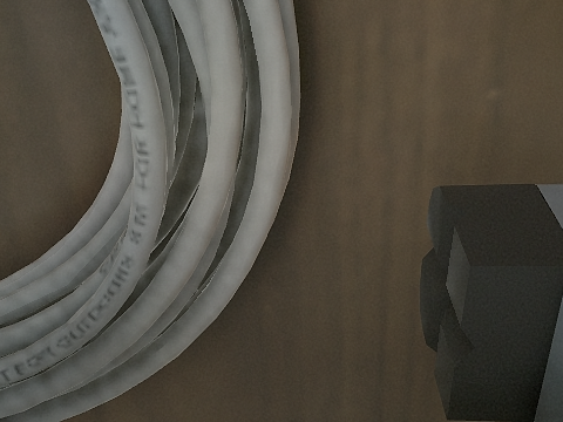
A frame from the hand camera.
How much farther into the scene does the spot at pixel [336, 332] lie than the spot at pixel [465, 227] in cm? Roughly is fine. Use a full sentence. Relative to the spot at pixel [465, 227], the spot at pixel [336, 332] is further back by 10 cm.
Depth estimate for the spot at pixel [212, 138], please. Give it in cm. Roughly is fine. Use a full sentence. Relative to the camera, the spot at pixel [212, 138] sits at a depth of 12 cm.
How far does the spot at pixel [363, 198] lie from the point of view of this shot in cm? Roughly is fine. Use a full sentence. Measured from the camera, the spot at pixel [363, 198] is 16 cm away.
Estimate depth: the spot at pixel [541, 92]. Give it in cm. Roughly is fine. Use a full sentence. The estimated depth of the spot at pixel [541, 92] from the camera is 15 cm.
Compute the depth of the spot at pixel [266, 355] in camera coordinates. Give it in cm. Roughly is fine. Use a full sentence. In camera coordinates, the spot at pixel [266, 355] has a depth of 18 cm.
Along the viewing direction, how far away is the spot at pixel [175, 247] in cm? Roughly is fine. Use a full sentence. Looking through the camera, the spot at pixel [175, 247] is about 13 cm away.
